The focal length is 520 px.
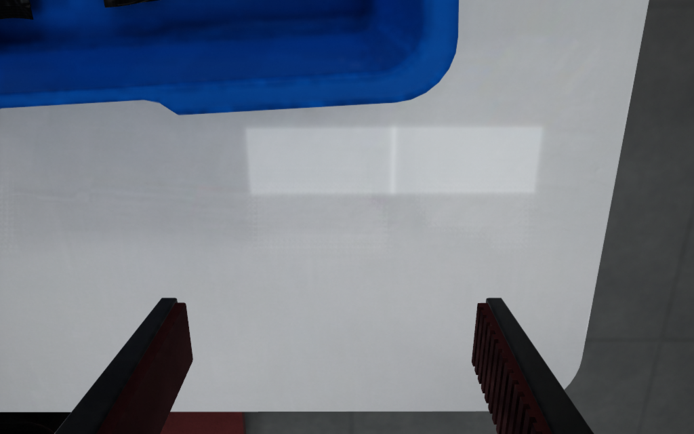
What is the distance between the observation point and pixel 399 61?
206mm

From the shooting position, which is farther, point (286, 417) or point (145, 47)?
point (286, 417)

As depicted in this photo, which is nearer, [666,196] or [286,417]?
[666,196]

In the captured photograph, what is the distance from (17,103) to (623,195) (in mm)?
927

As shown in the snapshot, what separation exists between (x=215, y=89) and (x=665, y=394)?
3.834 feet

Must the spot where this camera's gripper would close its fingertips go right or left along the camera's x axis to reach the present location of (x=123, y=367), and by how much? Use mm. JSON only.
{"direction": "left", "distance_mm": 49}

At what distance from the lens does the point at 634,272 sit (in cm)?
95.5

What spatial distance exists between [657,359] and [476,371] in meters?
1.063

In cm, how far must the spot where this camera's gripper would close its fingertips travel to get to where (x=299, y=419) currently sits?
98.3

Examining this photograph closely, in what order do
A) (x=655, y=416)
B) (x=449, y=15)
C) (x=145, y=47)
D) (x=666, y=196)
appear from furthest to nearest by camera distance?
(x=655, y=416) > (x=666, y=196) > (x=145, y=47) > (x=449, y=15)

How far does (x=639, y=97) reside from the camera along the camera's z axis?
844mm

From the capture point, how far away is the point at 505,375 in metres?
0.128

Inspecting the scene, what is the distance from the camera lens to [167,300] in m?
0.155

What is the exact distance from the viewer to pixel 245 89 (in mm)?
206

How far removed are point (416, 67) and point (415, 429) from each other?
1.018 metres

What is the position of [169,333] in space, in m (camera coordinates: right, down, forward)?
(-0.048, 0.032, 0.142)

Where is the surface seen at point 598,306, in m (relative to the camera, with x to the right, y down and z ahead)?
(0.475, 0.169, 0.980)

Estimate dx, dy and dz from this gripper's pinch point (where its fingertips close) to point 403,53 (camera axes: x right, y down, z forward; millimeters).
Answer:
(27, -96, 36)

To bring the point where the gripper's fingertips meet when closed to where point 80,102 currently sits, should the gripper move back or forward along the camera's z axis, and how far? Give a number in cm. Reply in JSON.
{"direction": "forward", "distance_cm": 3.4}

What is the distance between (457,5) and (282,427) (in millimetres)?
1039

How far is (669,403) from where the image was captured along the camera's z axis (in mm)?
1058

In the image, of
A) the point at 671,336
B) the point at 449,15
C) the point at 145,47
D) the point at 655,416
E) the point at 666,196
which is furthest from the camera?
the point at 655,416

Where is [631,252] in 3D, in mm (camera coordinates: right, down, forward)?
(515, 64, 941)

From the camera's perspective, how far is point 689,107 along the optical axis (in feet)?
2.788

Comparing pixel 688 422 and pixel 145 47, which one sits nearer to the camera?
pixel 145 47

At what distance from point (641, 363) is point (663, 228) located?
0.942ft

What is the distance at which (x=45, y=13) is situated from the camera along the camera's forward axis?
0.273 m
